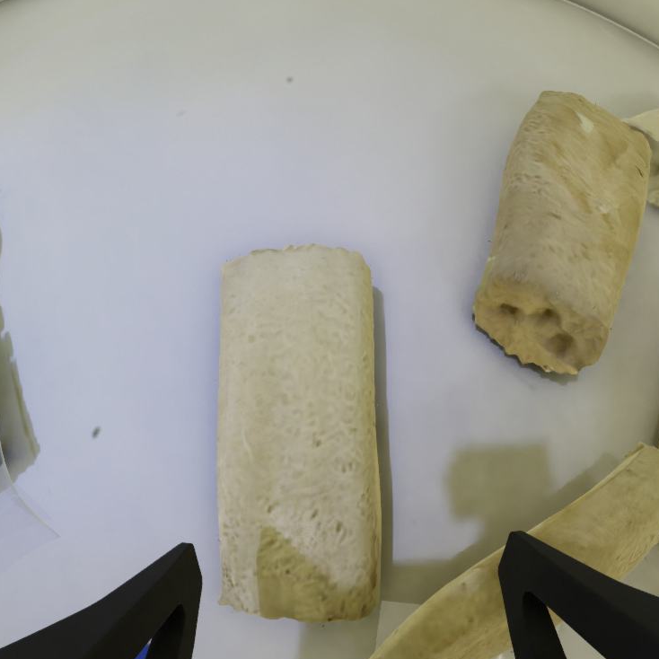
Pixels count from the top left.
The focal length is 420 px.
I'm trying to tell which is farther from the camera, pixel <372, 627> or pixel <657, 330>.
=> pixel <657, 330>
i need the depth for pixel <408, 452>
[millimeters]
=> 176 millimetres
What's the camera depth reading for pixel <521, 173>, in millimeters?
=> 162 millimetres
